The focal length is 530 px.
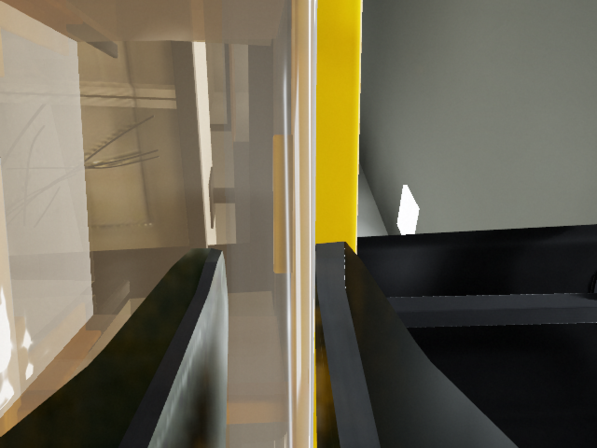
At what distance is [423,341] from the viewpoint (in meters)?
1.579

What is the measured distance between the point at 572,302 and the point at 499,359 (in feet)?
0.842

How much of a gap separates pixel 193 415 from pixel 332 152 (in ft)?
0.313

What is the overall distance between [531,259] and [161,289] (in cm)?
168.8

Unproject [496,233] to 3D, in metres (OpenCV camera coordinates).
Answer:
(0.551, 0.027, 1.465)

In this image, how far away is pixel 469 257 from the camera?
1.565 metres

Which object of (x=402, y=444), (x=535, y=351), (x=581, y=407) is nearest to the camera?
(x=402, y=444)

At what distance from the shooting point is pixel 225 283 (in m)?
0.076

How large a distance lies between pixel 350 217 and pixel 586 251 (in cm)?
167.8

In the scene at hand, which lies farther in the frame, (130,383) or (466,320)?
(466,320)

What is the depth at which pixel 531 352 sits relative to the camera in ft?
5.092

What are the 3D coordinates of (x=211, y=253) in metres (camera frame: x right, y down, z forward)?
(-0.012, 0.004, 0.072)

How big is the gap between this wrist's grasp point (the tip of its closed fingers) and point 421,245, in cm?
145.7

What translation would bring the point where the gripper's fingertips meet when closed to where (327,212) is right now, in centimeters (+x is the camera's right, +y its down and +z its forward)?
(1.1, -1.8, 6.2)

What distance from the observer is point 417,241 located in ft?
4.813

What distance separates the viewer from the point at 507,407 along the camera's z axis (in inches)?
55.01

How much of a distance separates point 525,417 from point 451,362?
9.27 inches

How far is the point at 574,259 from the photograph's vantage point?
1601 mm

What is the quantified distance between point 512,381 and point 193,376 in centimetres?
158.9

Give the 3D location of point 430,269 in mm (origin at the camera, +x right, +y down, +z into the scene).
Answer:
(395, 135, 1578)

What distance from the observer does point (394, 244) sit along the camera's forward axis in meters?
1.471

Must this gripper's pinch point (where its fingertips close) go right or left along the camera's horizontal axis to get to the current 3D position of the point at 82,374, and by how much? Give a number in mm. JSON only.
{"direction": "left", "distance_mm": 16}

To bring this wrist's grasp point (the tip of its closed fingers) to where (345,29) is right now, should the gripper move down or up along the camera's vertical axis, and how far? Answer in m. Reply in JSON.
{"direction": "up", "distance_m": 0.065}

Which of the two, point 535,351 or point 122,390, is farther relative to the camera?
point 535,351

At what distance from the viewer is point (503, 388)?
56.86 inches

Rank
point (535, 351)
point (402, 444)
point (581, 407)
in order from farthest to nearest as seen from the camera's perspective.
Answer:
point (535, 351), point (581, 407), point (402, 444)

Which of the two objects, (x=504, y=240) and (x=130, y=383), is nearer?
(x=130, y=383)
